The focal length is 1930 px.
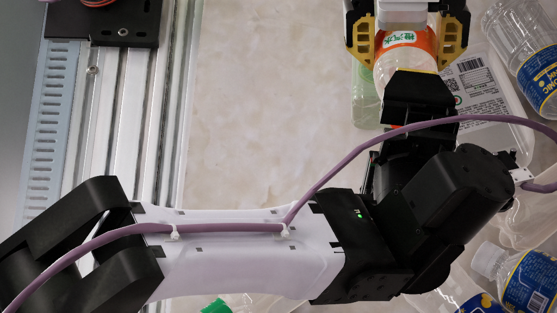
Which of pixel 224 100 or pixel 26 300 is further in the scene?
pixel 224 100

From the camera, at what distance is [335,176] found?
1864 millimetres

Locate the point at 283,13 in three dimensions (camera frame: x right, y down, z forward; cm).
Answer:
(0.5, -14.6, 197.0)

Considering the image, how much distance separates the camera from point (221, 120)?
6.238ft

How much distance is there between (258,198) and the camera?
1.852 meters

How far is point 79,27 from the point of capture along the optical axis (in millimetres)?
1960

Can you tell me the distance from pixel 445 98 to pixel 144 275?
1.280 feet

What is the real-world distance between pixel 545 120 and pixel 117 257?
700 millimetres

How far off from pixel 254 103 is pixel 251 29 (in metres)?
0.091

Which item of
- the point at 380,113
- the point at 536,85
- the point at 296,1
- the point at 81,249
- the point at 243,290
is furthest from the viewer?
the point at 296,1

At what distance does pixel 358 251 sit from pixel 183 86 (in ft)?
1.819

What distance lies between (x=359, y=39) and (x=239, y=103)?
0.227 metres

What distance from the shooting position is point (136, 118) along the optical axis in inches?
75.10

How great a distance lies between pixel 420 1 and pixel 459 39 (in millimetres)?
94

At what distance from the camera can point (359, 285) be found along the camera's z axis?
57.47 inches

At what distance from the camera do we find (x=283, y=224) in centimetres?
140.8

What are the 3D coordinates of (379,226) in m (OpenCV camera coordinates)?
(0.079, 0.055, 1.506)

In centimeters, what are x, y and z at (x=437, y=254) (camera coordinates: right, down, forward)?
(12.3, 7.6, 149.5)

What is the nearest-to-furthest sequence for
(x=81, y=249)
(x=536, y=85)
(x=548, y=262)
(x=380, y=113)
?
(x=81, y=249)
(x=380, y=113)
(x=548, y=262)
(x=536, y=85)

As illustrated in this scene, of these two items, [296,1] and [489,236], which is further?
[296,1]

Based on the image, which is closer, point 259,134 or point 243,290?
point 243,290

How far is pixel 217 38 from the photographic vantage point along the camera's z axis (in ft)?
6.414

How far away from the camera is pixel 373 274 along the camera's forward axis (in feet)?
4.776
